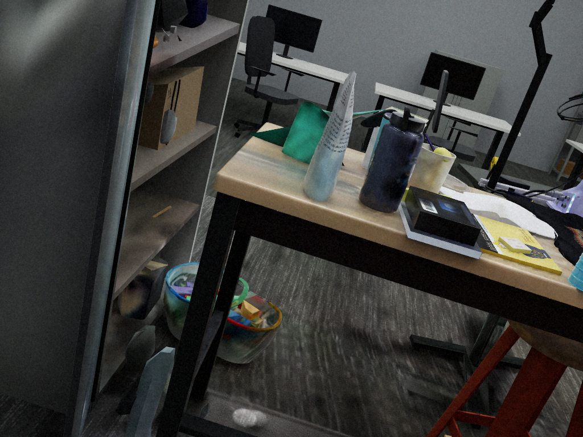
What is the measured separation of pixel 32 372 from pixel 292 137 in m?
1.119

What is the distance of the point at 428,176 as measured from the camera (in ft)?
4.500

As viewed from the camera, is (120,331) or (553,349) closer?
(553,349)

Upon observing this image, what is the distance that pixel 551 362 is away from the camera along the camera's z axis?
5.183ft

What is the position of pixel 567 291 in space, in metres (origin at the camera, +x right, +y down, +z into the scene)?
(0.553, 0.147, 1.112)

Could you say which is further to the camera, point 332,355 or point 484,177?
point 332,355

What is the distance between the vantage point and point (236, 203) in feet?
3.739

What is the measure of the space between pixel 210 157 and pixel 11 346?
109.7 cm

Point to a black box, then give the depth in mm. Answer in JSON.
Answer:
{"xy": [456, 225], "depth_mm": 1095}

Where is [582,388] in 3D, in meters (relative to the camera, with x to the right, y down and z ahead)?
(0.848, 0.496, 1.616)

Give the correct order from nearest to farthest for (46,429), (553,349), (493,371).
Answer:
(553,349) < (46,429) < (493,371)

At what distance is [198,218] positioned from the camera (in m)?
2.536

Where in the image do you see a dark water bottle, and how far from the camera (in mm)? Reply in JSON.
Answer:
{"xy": [404, 148], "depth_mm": 1131}

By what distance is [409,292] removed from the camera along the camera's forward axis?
10.672ft

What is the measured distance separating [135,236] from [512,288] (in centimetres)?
139.8

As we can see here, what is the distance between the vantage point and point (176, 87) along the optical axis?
1866mm

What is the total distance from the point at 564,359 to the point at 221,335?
1053mm

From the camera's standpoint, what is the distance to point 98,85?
1385 mm

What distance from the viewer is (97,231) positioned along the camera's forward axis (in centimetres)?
110.0

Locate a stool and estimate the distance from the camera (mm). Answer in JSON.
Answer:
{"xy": [535, 394], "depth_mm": 1608}
